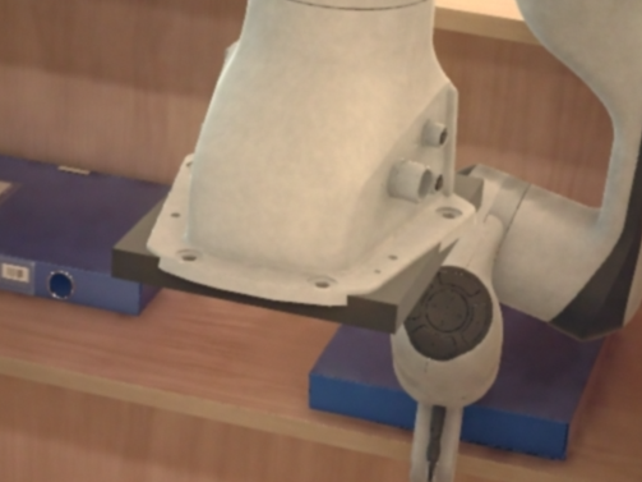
What distance separates point (189, 331) from the camera? (in m) Leave out the unit. 2.19
What distance separates point (403, 60) from the camera? (in m) Leave out the unit. 1.34
What distance separates point (477, 30) from the camera? (in m) Leave out the unit. 1.83
What distance separates point (627, 400) from the camera? (in m) Leave out the unit. 2.13
What distance separates point (1, 224) from the camera? (in m) Leave out the unit. 2.29
What distance separates point (310, 356) from the camera? (in m) Leave out the unit. 2.16
